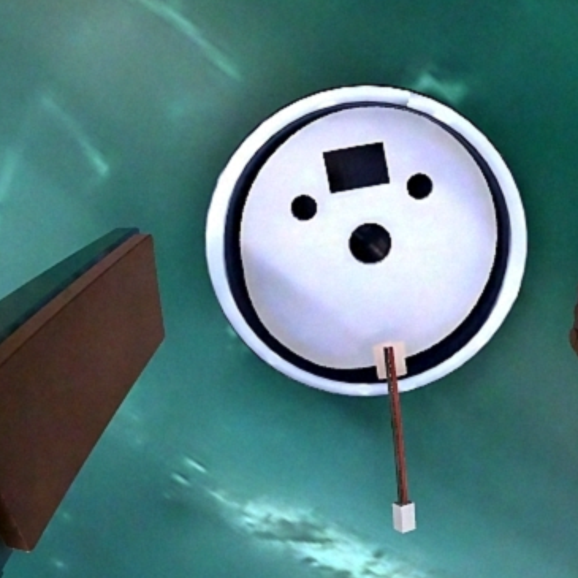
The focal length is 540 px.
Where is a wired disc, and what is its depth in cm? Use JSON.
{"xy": [301, 311], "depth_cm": 11.3}
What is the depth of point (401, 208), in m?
0.106
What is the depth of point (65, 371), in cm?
5.8
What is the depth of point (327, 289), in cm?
11.2
